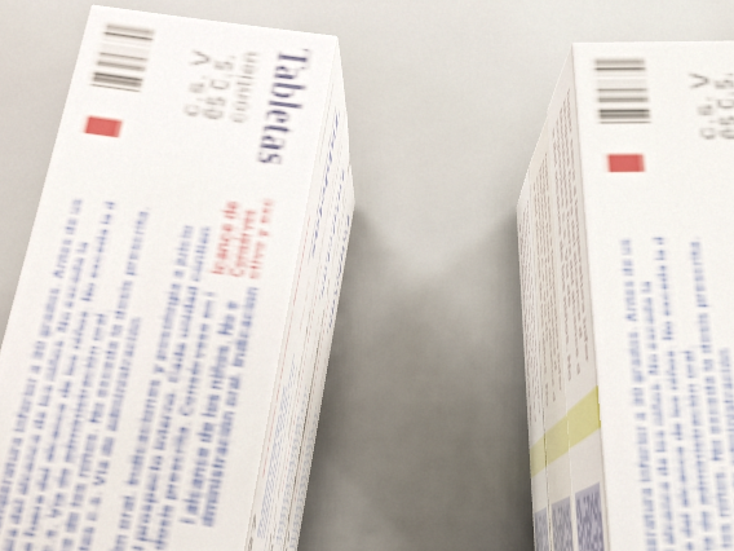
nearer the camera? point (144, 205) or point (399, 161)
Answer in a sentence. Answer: Pretty sure it's point (144, 205).
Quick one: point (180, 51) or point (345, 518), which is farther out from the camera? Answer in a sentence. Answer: Point (345, 518) is farther.
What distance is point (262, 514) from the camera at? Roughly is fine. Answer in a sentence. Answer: I'd say 16 centimeters.
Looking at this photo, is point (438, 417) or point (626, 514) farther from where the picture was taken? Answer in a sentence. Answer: Point (438, 417) lies farther out.
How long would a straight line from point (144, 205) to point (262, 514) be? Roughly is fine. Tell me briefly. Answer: About 5 centimeters apart.
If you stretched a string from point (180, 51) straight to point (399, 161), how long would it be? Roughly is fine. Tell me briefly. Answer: About 9 centimeters, straight-line.
